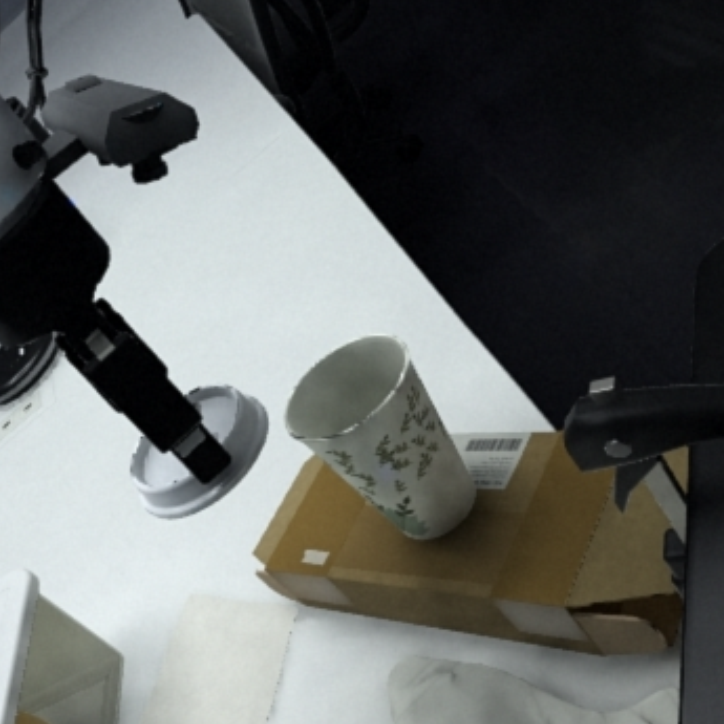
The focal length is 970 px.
**Question:** Which is farther from the spot the photo was taken from, the paper cup at pixel (x=359, y=403) or the flat off-white sheet at pixel (x=221, y=651)?
[1] the flat off-white sheet
[2] the paper cup
**Answer:** 1

**Question:** Seen from the camera, which is farther off, the spot at (x=408, y=525) or the spot at (x=441, y=194)?
[1] the spot at (x=408, y=525)
[2] the spot at (x=441, y=194)
**Answer:** 2

**Question:** Tell me how far it is between the flat off-white sheet at pixel (x=221, y=651) and the paper cup at pixel (x=359, y=403).
[1] 9.8 inches
[2] 29.9 inches
[3] 17.1 inches
[4] 5.6 inches
**Answer:** 1

**Question:** Guess how far the spot at (x=43, y=282) is from the lens.
[1] 8.6 inches
[2] 17.4 inches
[3] 35.3 inches
[4] 4.3 inches
**Answer:** 2

**Question:** How far from the camera would you say the spot at (x=173, y=324) is?
[1] 90.3 inches
[2] 45.0 inches
[3] 63.8 inches
[4] 128.0 inches
**Answer:** 2

**Question:** how far apart the spot at (x=238, y=223) and the spot at (x=544, y=546)
[1] 125.4 inches
[2] 30.0 inches
[3] 61.3 inches
**Answer:** 2

